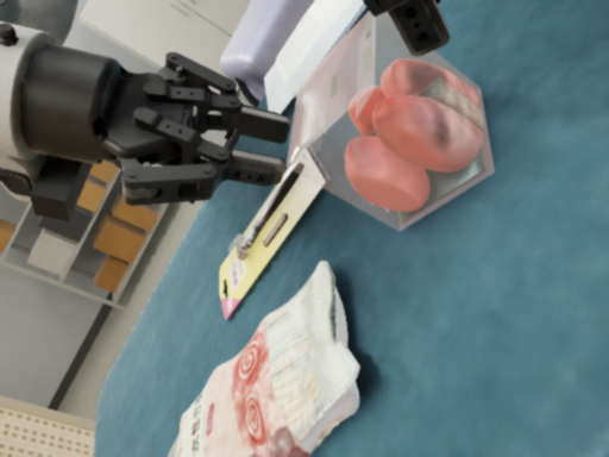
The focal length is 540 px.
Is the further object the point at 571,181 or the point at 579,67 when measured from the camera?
the point at 579,67

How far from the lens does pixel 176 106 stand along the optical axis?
1.266ft

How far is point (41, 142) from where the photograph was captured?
357 millimetres

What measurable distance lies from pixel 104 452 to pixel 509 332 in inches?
24.97

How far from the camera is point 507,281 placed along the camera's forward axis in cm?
29.1

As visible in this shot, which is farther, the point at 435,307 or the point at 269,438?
the point at 269,438

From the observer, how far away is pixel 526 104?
1.112 feet

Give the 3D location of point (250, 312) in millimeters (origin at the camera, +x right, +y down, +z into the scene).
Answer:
(-54, 83, 539)

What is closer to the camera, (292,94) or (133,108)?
(133,108)

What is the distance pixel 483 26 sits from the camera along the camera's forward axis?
1.364 feet

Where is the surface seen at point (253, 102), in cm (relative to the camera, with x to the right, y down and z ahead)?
(-9.5, -23.6, 102.5)

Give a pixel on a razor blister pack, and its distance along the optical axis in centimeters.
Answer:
[302,193], 54.6 centimeters

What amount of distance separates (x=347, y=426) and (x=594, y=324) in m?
0.168

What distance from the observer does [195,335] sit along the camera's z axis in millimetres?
636

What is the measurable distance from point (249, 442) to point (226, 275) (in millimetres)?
257

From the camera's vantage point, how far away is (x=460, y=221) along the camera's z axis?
0.342m

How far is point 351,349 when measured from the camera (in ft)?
1.241

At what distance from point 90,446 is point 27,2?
0.933 m
